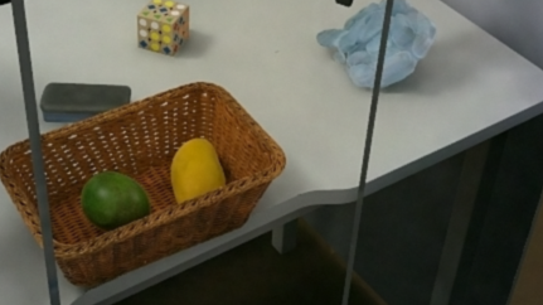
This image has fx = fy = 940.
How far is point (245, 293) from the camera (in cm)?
197.7
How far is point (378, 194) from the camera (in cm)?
185.3
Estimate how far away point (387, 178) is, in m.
1.186
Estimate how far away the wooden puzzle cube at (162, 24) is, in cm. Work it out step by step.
Real span ≈ 7.7 cm
Edges: (156, 51), (169, 0)
Span in pixels = √((169 - 156)² + (51 - 0)²) = 53 px
Distance from the camera = focal length · real span / span in pixels = 940 · 7.7 / 53 = 136.6 cm
